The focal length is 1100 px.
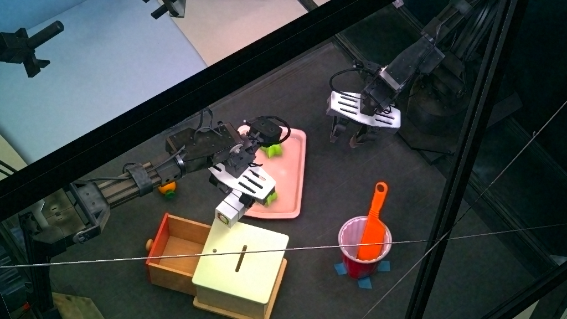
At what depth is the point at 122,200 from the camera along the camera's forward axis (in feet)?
5.808

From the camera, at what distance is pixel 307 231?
2.248m

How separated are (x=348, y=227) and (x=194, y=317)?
0.346 meters

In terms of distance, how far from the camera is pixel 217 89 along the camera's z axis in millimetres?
854

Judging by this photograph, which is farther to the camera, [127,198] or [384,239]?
[384,239]

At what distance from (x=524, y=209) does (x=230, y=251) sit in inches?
25.11

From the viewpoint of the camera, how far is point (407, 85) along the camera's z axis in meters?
2.054

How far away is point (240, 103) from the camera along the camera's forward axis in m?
2.411

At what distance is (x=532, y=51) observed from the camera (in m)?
2.282

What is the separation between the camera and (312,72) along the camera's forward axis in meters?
2.463

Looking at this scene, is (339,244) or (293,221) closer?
(339,244)

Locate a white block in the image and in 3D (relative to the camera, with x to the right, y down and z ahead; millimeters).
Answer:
(231,196), at (-97, 69, 2041)

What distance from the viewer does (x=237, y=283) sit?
206.5cm

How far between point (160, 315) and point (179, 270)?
9.7 cm

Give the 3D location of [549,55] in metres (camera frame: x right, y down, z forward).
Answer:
(0.538, -0.210, 2.233)

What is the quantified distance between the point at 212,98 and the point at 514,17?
40.1 centimetres

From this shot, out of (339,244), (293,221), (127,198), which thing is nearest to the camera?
(127,198)

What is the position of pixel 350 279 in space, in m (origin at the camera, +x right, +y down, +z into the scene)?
(0.133, 0.239, 2.195)

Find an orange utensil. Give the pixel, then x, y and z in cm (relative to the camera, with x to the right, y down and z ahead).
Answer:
(369,236), at (16.8, 15.0, 215.2)
